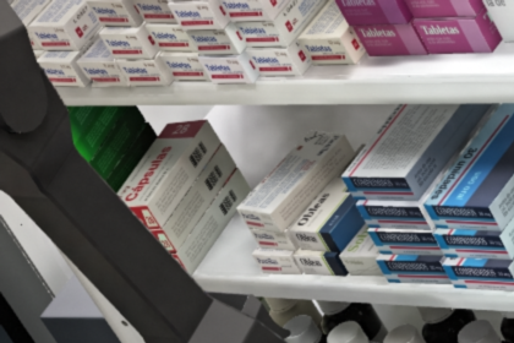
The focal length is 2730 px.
physical length of the flat white carton at pixel 278,213 - 0.3 ft
